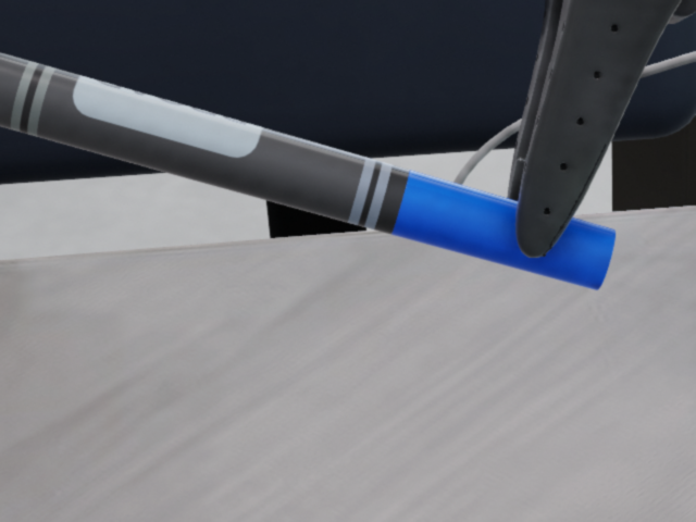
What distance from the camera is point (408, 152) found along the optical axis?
1.285m

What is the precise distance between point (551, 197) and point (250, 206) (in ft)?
6.106

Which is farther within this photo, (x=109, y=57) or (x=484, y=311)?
(x=109, y=57)

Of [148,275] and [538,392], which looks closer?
[538,392]

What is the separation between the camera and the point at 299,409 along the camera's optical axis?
2.296 ft

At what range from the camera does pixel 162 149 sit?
1.507ft

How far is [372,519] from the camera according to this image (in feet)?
2.132

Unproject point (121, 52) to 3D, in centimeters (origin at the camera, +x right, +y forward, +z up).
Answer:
(-12.8, 125.1, 11.7)

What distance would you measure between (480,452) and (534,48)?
0.603 m

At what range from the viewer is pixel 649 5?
438 mm

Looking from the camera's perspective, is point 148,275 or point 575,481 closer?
point 575,481

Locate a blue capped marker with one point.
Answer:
[100,115]

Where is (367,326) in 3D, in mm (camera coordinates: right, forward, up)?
(6, 736, -22)

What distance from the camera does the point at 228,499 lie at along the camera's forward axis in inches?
26.12

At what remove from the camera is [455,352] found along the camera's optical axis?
0.719 metres

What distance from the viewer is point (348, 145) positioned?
127.5cm

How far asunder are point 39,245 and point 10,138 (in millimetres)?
1011

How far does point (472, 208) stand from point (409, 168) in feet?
6.197
